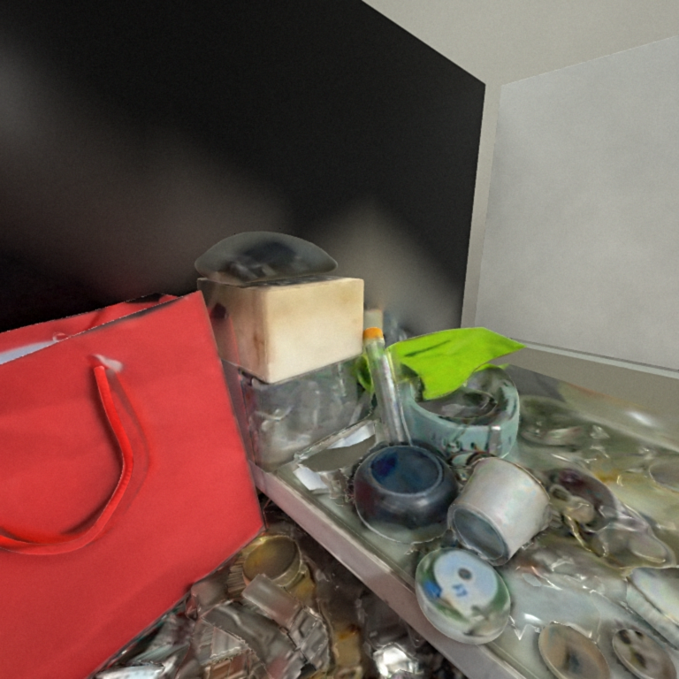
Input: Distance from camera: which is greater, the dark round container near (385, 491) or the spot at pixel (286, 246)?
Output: The spot at pixel (286, 246) is deeper.
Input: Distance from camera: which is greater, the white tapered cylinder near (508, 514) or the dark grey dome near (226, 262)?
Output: The dark grey dome is deeper.
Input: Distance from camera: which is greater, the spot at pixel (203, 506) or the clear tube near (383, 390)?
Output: The clear tube near (383, 390) is deeper.
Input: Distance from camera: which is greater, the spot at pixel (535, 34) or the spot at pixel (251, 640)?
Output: The spot at pixel (535, 34) is deeper.
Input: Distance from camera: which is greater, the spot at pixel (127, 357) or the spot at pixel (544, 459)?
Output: The spot at pixel (544, 459) is deeper.
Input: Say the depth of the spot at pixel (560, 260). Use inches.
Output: That's 17.9 inches.
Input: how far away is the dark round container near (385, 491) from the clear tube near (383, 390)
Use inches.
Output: Around 2.8 inches, point to point.
